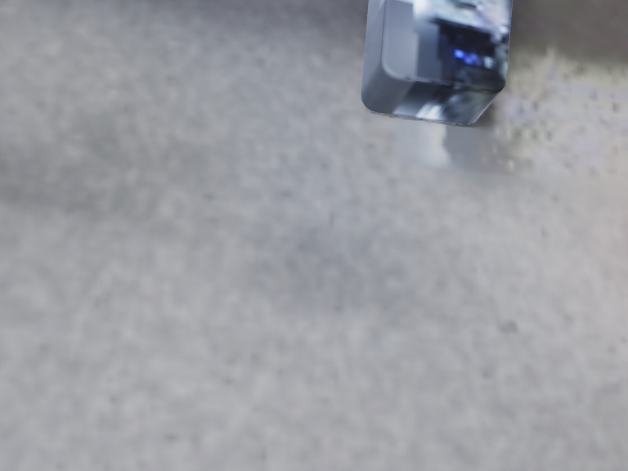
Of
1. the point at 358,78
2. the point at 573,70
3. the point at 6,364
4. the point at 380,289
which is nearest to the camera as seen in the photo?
the point at 6,364

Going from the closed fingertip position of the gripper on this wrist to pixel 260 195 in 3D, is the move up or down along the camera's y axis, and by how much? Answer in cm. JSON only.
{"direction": "up", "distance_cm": 4.7}

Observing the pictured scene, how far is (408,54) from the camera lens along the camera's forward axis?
0.63 m

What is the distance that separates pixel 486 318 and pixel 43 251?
0.29 meters

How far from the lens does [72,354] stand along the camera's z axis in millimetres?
554

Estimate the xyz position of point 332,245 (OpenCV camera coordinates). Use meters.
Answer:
(0.012, 0.007, 0.621)

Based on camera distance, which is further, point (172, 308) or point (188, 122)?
point (188, 122)

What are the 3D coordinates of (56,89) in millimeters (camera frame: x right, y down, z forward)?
(-168, -96, 613)

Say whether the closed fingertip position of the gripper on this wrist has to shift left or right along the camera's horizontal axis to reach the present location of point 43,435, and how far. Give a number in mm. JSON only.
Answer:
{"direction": "left", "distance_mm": 154}

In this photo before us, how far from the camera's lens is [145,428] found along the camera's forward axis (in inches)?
21.61

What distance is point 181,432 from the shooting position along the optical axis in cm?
55.3

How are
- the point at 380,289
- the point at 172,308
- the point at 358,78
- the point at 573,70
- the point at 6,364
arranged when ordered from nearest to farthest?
the point at 6,364 < the point at 172,308 < the point at 380,289 < the point at 358,78 < the point at 573,70

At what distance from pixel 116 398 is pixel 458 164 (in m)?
0.29

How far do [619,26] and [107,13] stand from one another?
0.40m

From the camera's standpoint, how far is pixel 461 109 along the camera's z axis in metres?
0.66

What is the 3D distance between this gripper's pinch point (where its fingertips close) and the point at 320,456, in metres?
0.49

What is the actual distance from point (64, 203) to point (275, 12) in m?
0.21

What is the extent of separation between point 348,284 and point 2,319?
0.708 ft

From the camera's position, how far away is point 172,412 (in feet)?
1.82

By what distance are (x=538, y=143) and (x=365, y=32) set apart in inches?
5.89

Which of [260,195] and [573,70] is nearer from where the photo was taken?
[260,195]

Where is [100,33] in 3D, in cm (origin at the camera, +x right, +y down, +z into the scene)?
(-14.4, -13.7, 63.7)

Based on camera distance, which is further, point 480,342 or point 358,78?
point 358,78

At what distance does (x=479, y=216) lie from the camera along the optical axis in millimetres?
657

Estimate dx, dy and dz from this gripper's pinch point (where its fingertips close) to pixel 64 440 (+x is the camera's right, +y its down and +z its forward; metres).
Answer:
(-0.143, 0.096, 0.440)

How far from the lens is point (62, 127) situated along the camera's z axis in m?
0.60

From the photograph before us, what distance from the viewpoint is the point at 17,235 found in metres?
0.57
